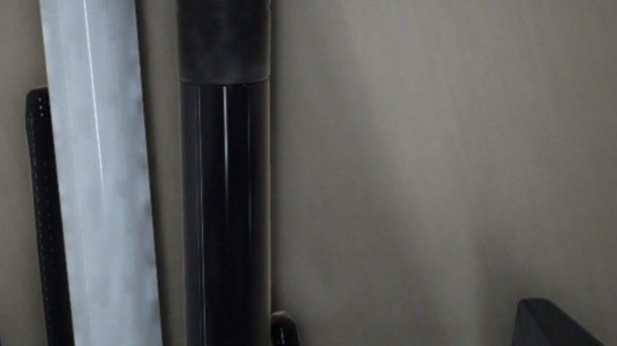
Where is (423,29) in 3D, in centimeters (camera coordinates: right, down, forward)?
(1.4, -1.7, 12.8)

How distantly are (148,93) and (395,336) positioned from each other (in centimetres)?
4.5

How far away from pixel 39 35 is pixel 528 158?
6.2cm

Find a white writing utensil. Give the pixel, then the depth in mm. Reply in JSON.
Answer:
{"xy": [106, 329], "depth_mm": 124}

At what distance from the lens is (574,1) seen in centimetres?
12.8

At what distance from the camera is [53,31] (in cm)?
11.6

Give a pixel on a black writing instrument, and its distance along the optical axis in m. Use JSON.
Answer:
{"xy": [216, 115], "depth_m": 0.118}

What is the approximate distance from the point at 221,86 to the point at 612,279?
0.189 ft

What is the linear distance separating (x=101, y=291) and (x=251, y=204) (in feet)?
0.067

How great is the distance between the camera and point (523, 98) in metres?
0.130

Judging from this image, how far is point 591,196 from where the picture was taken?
0.134m

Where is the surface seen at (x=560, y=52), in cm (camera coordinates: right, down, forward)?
(3.1, -1.5, 12.9)

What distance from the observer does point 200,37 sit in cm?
11.6

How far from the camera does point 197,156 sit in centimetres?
12.0

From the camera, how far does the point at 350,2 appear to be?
12.7 cm

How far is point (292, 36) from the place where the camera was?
12.7 cm
